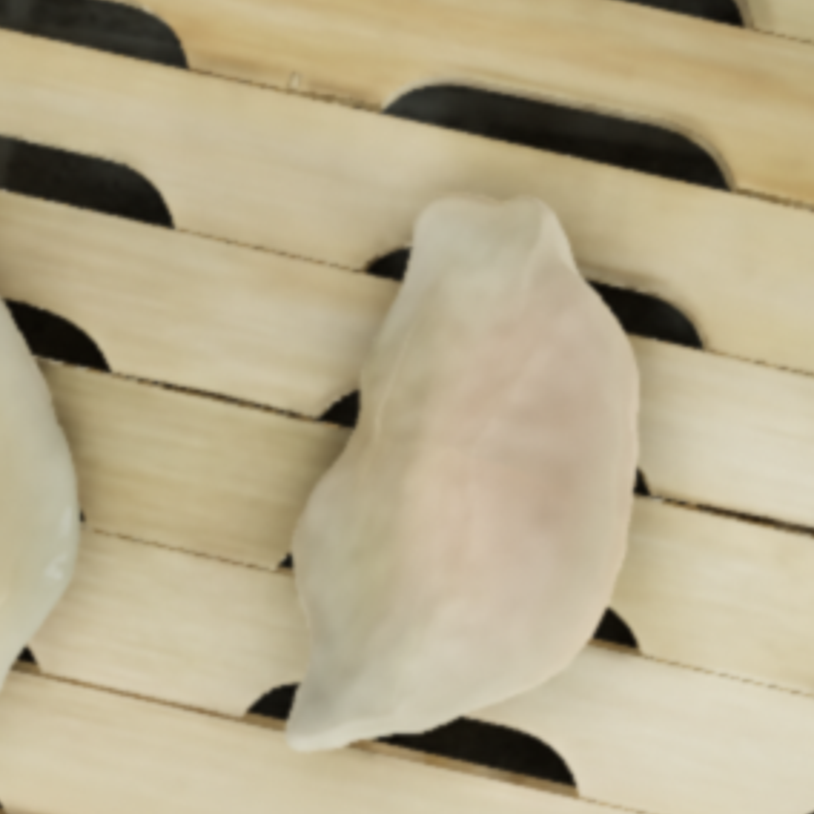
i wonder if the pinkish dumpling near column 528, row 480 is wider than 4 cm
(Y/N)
N

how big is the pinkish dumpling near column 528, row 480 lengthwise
4.1 cm

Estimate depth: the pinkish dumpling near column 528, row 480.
14.5 cm

